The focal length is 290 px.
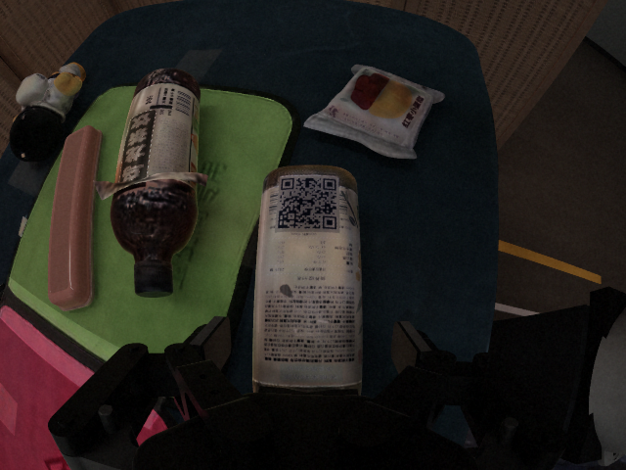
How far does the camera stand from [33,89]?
200 mm

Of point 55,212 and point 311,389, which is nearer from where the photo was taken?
point 311,389

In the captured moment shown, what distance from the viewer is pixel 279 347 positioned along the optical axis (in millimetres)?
137

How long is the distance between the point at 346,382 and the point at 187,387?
8.8 cm

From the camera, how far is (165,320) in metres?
0.19

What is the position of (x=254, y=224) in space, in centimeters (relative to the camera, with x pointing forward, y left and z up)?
(21.9, 4.4, 0.8)

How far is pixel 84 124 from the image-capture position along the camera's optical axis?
0.874ft

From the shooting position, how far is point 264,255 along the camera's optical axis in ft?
0.51

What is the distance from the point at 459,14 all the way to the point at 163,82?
0.69 metres

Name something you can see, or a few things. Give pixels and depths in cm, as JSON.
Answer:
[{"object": "dark brown tea bottle", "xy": [150, 190], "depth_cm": 16.1}, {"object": "white snack packet", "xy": [389, 122], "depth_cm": 22.2}, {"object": "long pink block", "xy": [68, 281], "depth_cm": 17.6}, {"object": "pale yellow drink bottle", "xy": [301, 285], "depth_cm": 14.6}]

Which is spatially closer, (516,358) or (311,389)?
(311,389)

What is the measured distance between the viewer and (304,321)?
140 mm

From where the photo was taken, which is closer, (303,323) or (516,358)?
(303,323)

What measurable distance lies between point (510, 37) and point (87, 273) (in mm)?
931

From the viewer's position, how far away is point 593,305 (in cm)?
18.7

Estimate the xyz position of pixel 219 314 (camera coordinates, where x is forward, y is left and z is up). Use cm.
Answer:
(19.6, 6.7, -5.7)

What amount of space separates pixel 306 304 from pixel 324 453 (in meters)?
0.09

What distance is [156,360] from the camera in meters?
0.10
